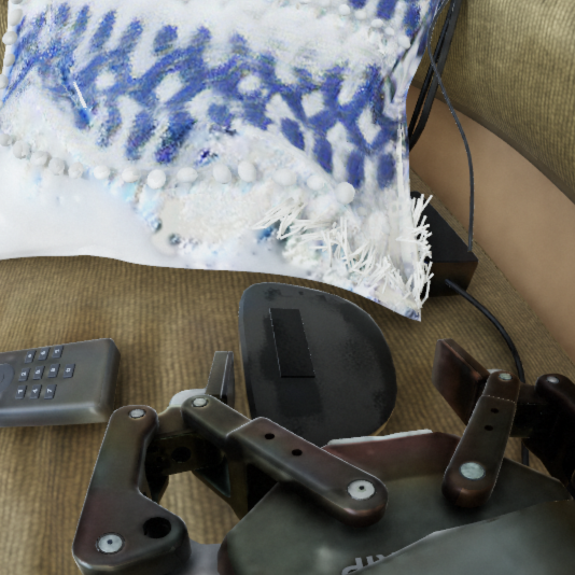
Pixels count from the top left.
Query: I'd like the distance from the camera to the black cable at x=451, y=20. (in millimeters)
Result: 235
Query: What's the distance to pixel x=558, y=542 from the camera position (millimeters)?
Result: 33
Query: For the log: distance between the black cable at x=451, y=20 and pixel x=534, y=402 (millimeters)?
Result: 271
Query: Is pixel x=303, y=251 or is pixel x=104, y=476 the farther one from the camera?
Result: pixel x=303, y=251
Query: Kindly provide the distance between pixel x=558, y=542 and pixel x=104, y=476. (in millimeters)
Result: 88
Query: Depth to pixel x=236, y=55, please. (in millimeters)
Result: 201
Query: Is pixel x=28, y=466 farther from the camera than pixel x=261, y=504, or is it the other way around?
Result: pixel x=28, y=466
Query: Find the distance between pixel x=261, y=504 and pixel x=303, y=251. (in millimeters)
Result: 152
